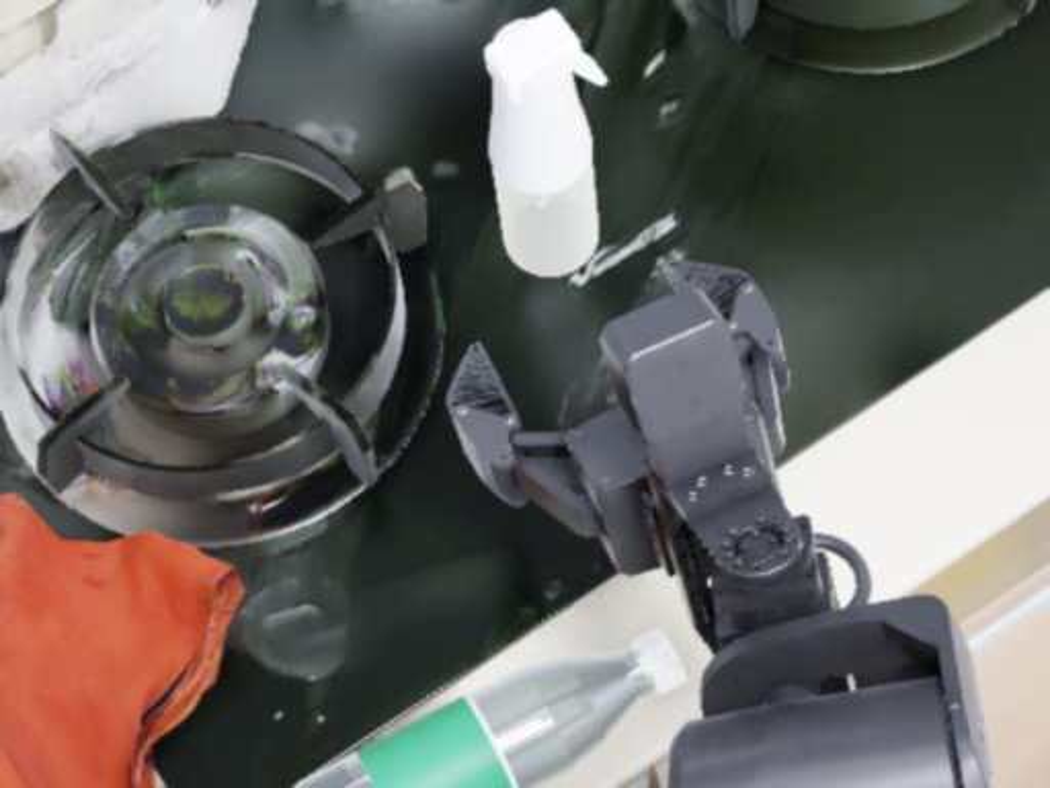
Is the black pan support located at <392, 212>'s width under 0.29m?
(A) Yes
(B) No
(A) Yes
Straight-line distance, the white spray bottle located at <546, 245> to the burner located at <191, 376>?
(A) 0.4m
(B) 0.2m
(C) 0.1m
(B) 0.2m
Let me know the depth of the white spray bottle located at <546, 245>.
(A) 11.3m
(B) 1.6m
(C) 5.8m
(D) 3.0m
(B) 1.6m
